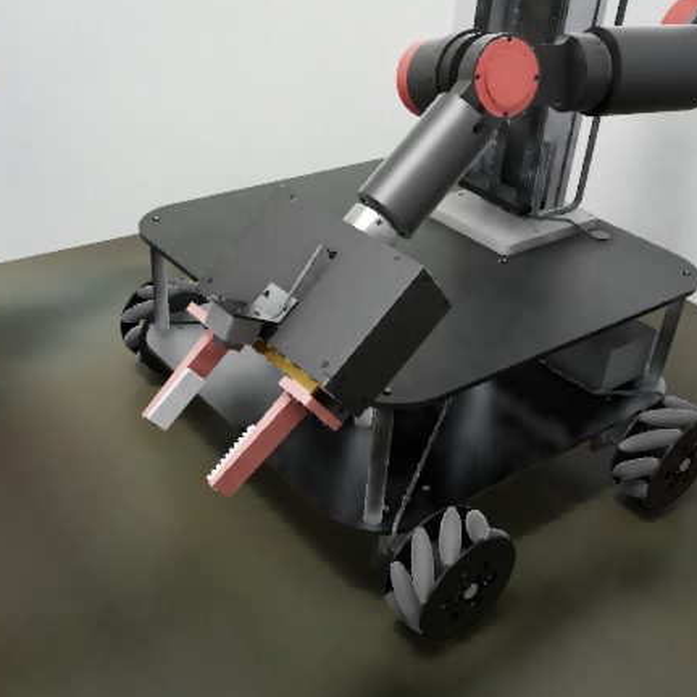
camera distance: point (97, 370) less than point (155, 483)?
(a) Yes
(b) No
b
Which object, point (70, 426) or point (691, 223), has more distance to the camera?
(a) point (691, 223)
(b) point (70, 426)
a
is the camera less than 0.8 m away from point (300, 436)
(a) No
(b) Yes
a
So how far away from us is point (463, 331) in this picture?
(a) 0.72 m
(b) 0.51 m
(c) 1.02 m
c
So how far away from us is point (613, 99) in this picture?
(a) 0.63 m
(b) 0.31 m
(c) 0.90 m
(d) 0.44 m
a
